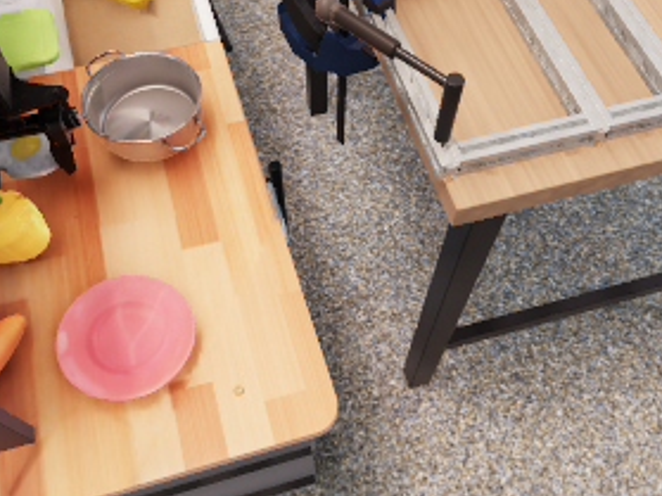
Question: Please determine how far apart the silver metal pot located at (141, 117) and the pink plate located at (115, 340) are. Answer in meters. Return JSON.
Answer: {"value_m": 0.208}

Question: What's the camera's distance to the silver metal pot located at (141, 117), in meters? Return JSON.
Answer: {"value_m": 0.534}

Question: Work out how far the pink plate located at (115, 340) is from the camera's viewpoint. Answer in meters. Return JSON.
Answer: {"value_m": 0.423}

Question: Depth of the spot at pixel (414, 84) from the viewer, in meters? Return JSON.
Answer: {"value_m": 0.539}

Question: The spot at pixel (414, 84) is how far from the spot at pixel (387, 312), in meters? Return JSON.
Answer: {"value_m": 0.546}

